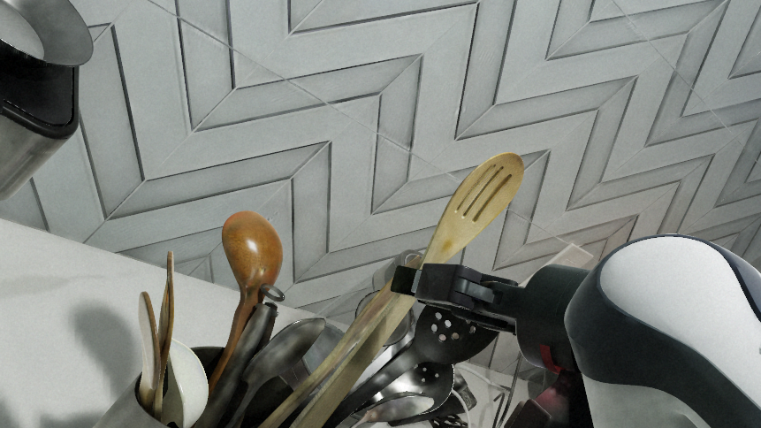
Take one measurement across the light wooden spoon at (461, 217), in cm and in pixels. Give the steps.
Physical size: about 11.7 cm
Edge pixels: (417, 265), (519, 156)
Size in the image = sqrt((519 - 417)^2 + (265 - 156)^2) = 149 px
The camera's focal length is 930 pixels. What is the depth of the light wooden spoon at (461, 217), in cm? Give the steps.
Depth = focal length * physical size / size in the image = 930 * 11.7 / 149 = 73.0 cm
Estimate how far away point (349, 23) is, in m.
0.957
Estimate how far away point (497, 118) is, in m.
1.172
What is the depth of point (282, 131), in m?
1.033
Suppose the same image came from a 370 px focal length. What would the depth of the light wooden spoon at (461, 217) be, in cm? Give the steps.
Depth = focal length * physical size / size in the image = 370 * 11.7 / 149 = 29.1 cm
